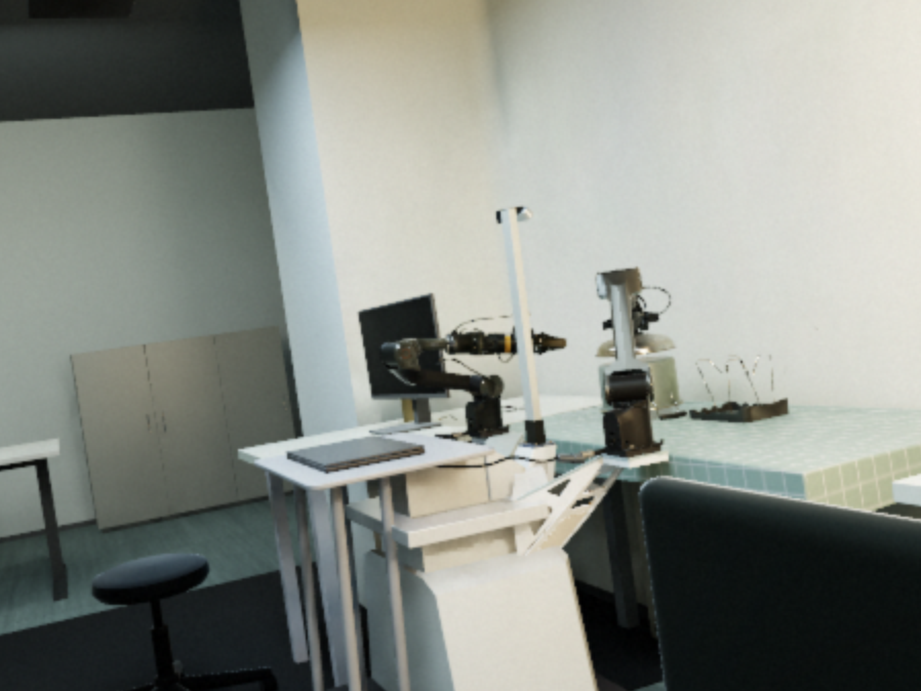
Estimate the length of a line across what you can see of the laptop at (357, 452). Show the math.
Real span ≈ 24.8 cm
Edge pixels: (301, 463), (411, 442)
Span in the image = √((411 − 301)² + (463 − 442)²) = 112 px
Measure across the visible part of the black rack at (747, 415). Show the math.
Real span ≈ 23.6 cm
Edge pixels: (689, 410), (789, 410)
Span in the image = 789 − 689 = 100 px
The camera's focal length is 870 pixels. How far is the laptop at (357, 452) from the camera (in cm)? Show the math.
Depth = focal length × real span / span in the image = 870 × 24.8 / 112 = 192.6 cm
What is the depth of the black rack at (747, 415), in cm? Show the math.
Depth = focal length × real span / span in the image = 870 × 23.6 / 100 = 205.3 cm
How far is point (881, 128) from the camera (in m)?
1.905
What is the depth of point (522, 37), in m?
3.117
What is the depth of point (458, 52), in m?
3.327
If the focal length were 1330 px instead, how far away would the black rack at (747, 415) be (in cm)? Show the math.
Depth = focal length × real span / span in the image = 1330 × 23.6 / 100 = 313.9 cm
